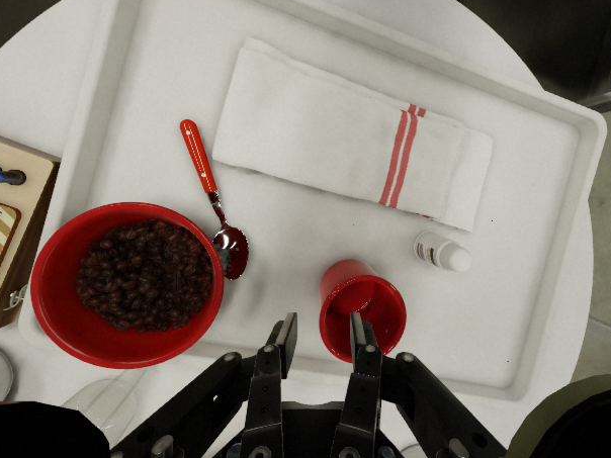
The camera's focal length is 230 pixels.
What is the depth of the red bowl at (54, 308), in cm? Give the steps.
True size: about 16.2 cm
Edges: (127, 202), (127, 368)
Apparent size = 368 - 202 = 166 px
Depth = focal length * true size / apparent size = 230 * 16.2 / 166 = 22.4 cm
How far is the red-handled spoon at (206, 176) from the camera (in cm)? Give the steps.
True size: about 18.9 cm
Edges: (187, 119), (241, 274)
Apparent size = sqrt((241 - 187)^2 + (274 - 119)^2) = 164 px
Depth = focal length * true size / apparent size = 230 * 18.9 / 164 = 26.5 cm
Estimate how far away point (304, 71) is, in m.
0.276
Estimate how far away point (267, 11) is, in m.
0.278
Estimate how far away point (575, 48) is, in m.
1.213
